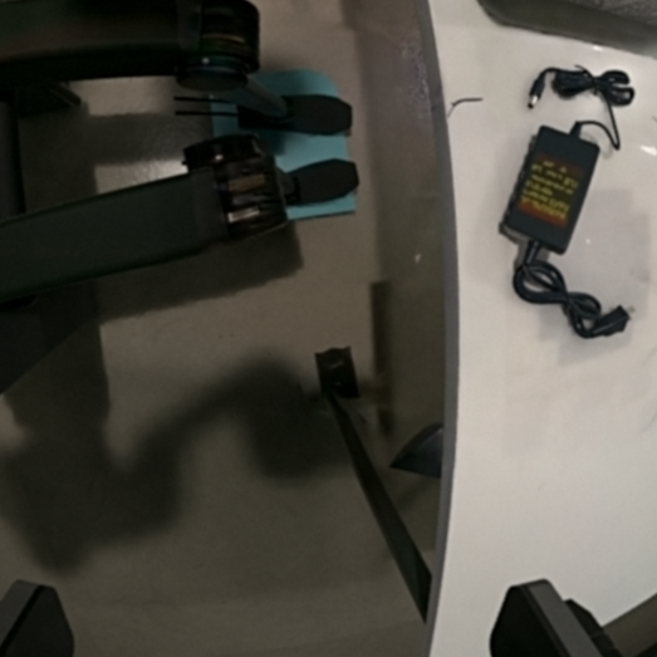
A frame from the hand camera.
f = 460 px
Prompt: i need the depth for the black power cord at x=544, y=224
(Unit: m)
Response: 0.305m

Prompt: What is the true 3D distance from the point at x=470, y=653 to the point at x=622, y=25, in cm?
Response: 72.7cm

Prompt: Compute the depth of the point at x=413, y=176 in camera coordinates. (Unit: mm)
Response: 1081mm

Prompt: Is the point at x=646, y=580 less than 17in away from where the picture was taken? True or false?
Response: false

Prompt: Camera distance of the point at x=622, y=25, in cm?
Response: 32.1cm

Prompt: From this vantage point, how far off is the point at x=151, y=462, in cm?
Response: 111.7cm

